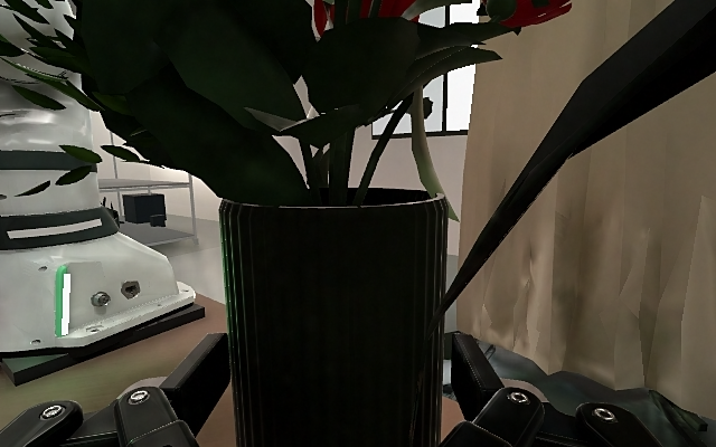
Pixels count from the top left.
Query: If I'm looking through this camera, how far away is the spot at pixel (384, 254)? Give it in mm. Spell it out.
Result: one hundred nineteen millimetres
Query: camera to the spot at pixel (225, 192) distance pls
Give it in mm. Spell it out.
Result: one hundred twenty-four millimetres
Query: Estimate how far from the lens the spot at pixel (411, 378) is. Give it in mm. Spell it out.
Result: one hundred thirty-two millimetres
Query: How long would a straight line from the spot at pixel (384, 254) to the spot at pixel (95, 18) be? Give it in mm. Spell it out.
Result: ninety-two millimetres
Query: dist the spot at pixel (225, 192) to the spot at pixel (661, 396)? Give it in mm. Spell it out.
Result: one thousand nine hundred eleven millimetres
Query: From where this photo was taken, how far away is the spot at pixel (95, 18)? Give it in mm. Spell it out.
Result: seventy-four millimetres
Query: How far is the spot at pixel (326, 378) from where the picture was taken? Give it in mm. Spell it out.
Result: one hundred twenty-two millimetres
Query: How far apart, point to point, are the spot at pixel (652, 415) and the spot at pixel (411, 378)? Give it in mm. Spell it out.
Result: one thousand seven hundred sixty-seven millimetres
